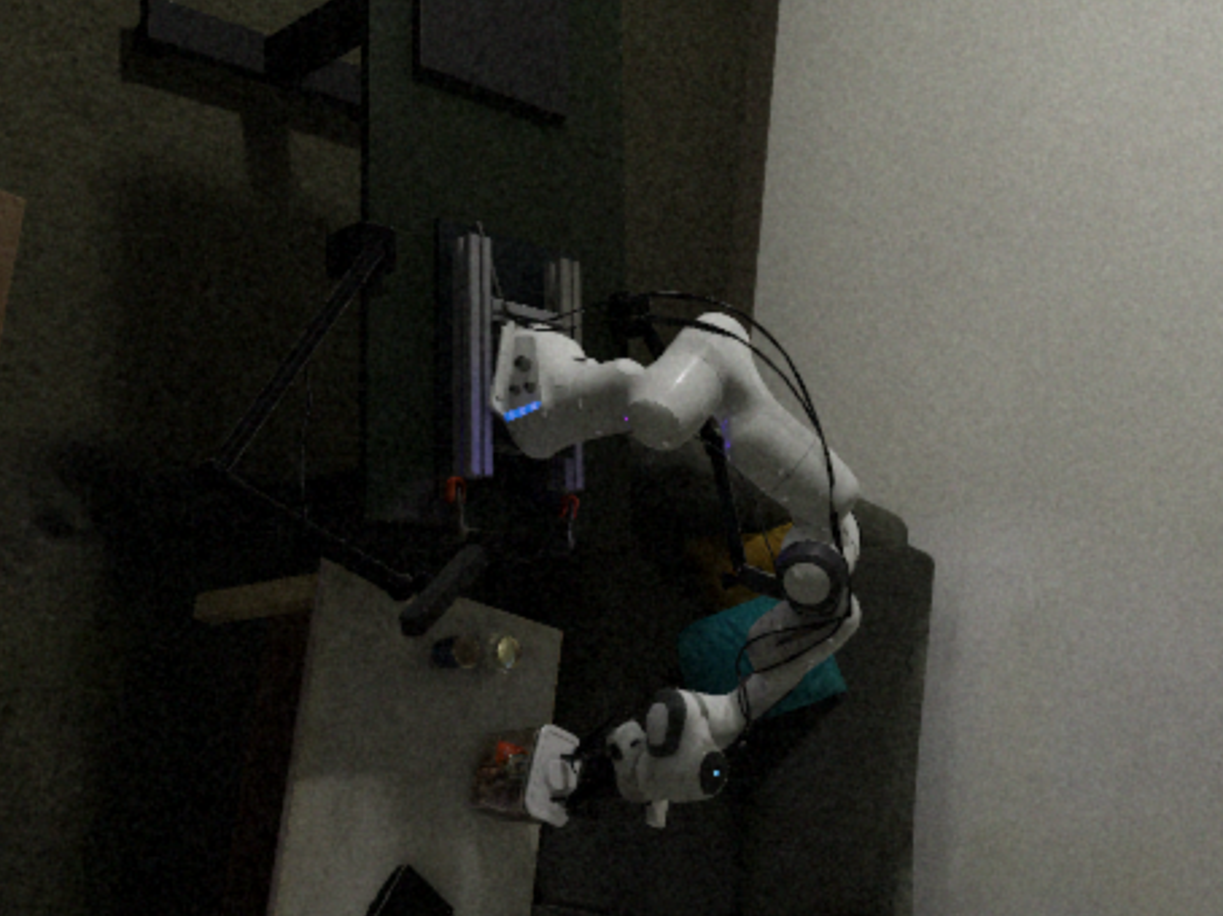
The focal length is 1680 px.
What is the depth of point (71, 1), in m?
3.174
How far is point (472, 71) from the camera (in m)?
2.768
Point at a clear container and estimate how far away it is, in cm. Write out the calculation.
Location: (502, 785)
Edges: (500, 733), (508, 821)
Span in pixels = sqrt((508 - 500)^2 + (821 - 733)^2) = 88 px
Real span ≈ 15.5 cm
Depth = focal length * real span / span in pixels = 1680 * 15.5 / 88 = 295.9 cm
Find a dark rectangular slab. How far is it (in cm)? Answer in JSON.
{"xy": [480, 36], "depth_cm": 279.0}
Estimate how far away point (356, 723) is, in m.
2.841
